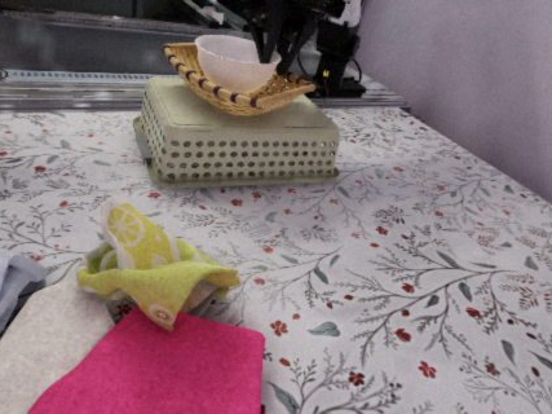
Who's farther from the camera here, the cream white towel located at (5, 370) or the green plastic basket located at (294, 119)? green plastic basket
Distance of pixel (513, 388) from the lens (metres)? 0.403
Does pixel (516, 7) or pixel (211, 166) sit farther from the camera? pixel (516, 7)
How far away does pixel (10, 286) sit from the point where this was shot (metres)? 0.321
